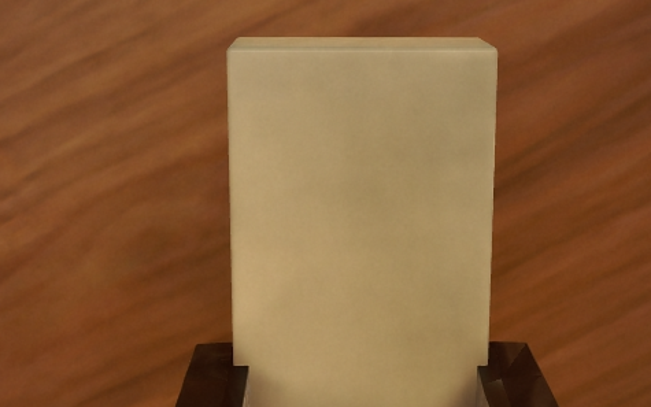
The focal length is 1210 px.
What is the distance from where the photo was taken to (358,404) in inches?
5.36

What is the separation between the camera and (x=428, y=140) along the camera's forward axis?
5.11 inches

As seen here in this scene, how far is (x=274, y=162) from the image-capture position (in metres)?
0.130

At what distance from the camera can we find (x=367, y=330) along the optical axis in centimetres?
13.4

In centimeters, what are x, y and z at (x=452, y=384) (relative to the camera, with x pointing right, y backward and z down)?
(1.4, -13.6, 2.0)

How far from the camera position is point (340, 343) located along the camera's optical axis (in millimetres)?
135

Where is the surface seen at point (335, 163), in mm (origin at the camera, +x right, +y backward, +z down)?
(1, -130, -4)

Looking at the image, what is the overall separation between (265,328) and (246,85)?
0.027m

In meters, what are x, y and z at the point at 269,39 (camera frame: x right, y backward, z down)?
(-0.006, -0.139, -0.019)

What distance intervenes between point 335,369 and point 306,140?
26 mm

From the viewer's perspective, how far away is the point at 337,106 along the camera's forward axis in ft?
0.424

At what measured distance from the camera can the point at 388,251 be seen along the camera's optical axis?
13.2cm

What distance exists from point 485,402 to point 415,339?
0.040ft

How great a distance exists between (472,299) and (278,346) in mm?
22

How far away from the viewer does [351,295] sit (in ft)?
0.438

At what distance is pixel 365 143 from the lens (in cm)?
13.0

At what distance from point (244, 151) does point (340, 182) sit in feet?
0.036

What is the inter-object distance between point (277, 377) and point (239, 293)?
11 mm
